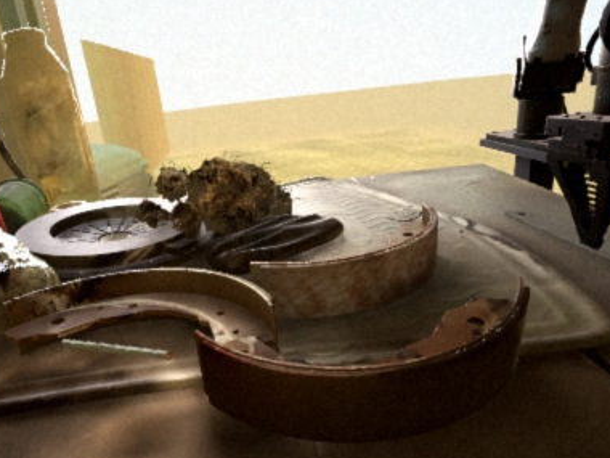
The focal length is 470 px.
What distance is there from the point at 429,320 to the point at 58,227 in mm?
416

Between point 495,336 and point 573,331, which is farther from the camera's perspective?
point 573,331

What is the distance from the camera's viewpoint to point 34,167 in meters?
0.644

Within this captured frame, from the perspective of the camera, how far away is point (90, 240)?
1.648ft

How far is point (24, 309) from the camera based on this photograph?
30.2 centimetres

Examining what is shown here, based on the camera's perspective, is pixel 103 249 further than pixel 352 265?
Yes

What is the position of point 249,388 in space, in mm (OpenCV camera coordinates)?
(-27, 75, 215)

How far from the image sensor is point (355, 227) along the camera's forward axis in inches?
20.32

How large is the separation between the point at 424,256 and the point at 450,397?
0.155 metres

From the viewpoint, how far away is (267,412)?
8.53 inches

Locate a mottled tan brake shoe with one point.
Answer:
[406, 249]

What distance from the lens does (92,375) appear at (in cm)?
27.6

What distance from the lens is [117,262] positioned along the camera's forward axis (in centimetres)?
42.7

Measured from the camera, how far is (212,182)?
0.472m

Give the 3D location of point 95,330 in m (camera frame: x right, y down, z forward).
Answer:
(-0.157, 0.076, 0.333)

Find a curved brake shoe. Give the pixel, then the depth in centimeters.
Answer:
(111, 306), 31.9 centimeters

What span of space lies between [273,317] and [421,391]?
0.305 feet

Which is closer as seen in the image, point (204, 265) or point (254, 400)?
point (254, 400)

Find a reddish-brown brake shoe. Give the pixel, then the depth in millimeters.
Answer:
(405, 407), 210 millimeters

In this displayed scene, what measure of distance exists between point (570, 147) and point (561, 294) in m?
0.113
